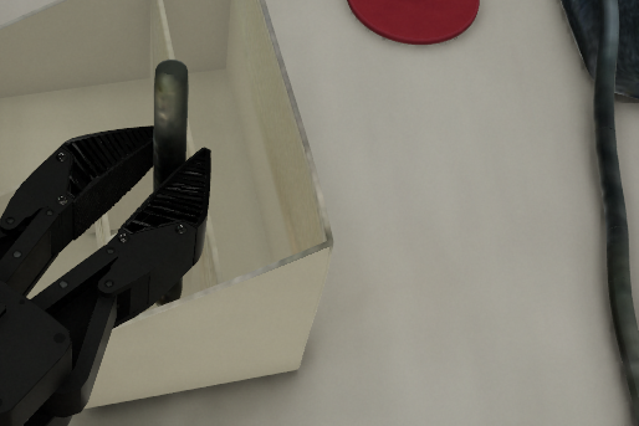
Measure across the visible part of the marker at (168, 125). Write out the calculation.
Real size ≈ 1.4 cm
Edge pixels: (154, 125), (187, 125)
Size in pixels = 187 − 154 = 33 px
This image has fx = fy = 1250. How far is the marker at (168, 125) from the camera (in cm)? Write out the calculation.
Distance from the camera = focal length × real size ÷ size in pixels = 1250 × 1.4 ÷ 33 = 53.0 cm
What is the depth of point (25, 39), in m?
0.743
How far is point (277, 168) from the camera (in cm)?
67.2
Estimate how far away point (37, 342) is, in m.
0.466
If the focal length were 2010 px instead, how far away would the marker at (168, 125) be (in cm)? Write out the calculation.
Distance from the camera = focal length × real size ÷ size in pixels = 2010 × 1.4 ÷ 33 = 85.3 cm
